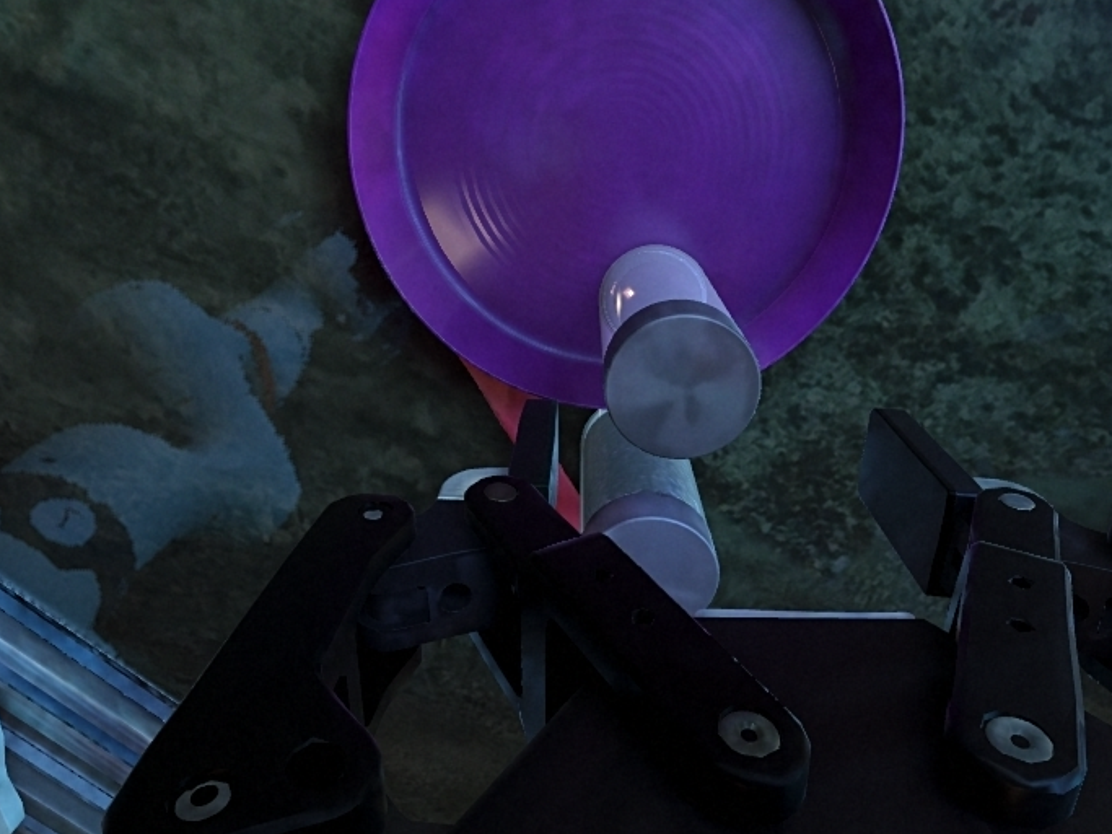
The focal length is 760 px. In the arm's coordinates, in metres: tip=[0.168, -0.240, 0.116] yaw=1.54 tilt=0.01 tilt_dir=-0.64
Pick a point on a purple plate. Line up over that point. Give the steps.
Purple plate: at (647, 38)
Where the gripper would land: (685, 377)
Gap right in the picture ≈ -0.008 m
Gap up in the picture ≈ 0.089 m
Picture right, in the arm's axes = (cos(yaw), sin(yaw)) = (cos(1.54), sin(1.54)) = (0.031, 1.000)
Picture up, in the arm's axes = (-sin(yaw), cos(yaw)) = (-1.000, 0.031)
Move = gap right × picture right + gap up × picture up = -0.008 × (0.031, 1.000) + 0.089 × (-1.000, 0.031) = (-0.089, -0.005) m
Goal = tip + move = (0.168, -0.240) + (-0.089, -0.005) = (0.079, -0.245) m
Distance to move = √((-0.089)² + (-0.005)²) = 0.089 m
Lined up before moving (within 0.02 m)? 0.089 ≥ 0.02, so no
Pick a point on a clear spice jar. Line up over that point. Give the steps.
Clear spice jar: at (652, 263)
Where the gripper would land: (685, 377)
Gap right in the picture ≈ -0.005 m
Gap up in the picture ≈ 0.017 m
Picture right, in the arm's axes = (cos(yaw), sin(yaw)) = (cos(1.54), sin(1.54)) = (0.031, 1.000)
Picture up, in the arm's axes = (-sin(yaw), cos(yaw)) = (-1.000, 0.031)
Move = gap right × picture right + gap up × picture up = -0.005 × (0.031, 1.000) + 0.017 × (-1.000, 0.031) = (-0.017, -0.004) m
Goal = tip + move = (0.168, -0.240) + (-0.017, -0.004) = (0.151, -0.244) m
Distance to move = √((-0.017)² + (-0.004)²) = 0.017 m
Lined up before moving (within 0.02 m)? 0.017 < 0.02, so yes
